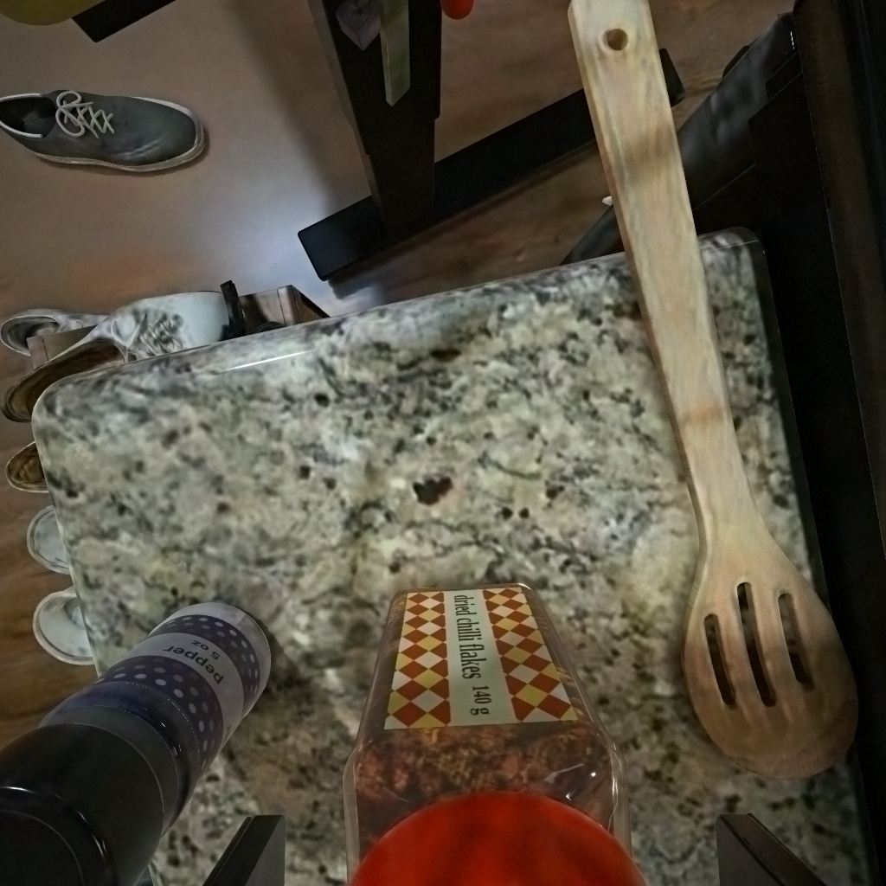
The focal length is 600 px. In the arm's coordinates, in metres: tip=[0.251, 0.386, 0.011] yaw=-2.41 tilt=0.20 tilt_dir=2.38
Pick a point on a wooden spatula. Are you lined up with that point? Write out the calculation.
Wooden spatula: at (647, 203)
Where the gripper would land: (467, 650)
Error right in the image ~ 0.063 m
Error up in the image ~ 0.166 m
Image right, in the arm's axes = (cos(yaw), sin(yaw)) = (cos(-2.41), sin(-2.41)) = (-0.744, -0.668)
Image up, in the arm's axes = (-sin(yaw), cos(yaw)) = (0.668, -0.744)
Move = error right * image right + error up * image up = 0.063 * (-0.744, -0.668) + 0.166 * (0.668, -0.744) = (0.064, -0.166) m
Goal = tip + move = (0.251, 0.386) + (0.064, -0.166) = (0.315, 0.220) m
Length of the move = sqrt(0.064**2 + (-0.166)**2) = 0.178 m
Lined up (within 0.02 m)? 0.178 >= 0.02, so no
